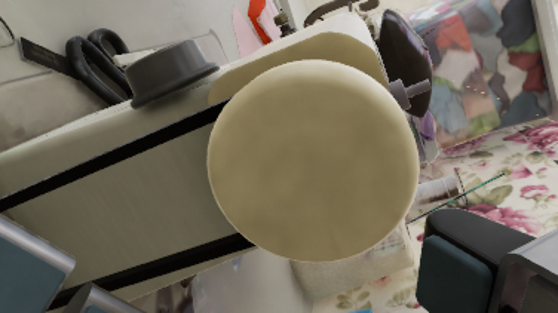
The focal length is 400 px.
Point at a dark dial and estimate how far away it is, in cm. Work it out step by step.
Location: (146, 79)
Edge pixels: (130, 88), (203, 53)
Span in pixels = sqrt((203 - 130)^2 + (88 - 53)^2) = 81 px
Actual span ≈ 3.9 cm
Distance = focal length * actual span / span in pixels = 400 * 3.9 / 81 = 19.3 cm
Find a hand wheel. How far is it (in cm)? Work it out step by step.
Location: (275, 152)
Edge pixels: (240, 89), (388, 237)
Span in pixels = sqrt((388 - 240)^2 + (237 - 89)^2) = 209 px
Actual span ≈ 7.4 cm
Distance = focal length * actual span / span in pixels = 400 * 7.4 / 209 = 14.2 cm
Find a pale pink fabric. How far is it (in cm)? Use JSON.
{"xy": [250, 39], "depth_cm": 81.1}
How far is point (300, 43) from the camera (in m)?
0.170
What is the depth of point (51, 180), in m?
0.195
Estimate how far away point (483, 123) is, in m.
0.863
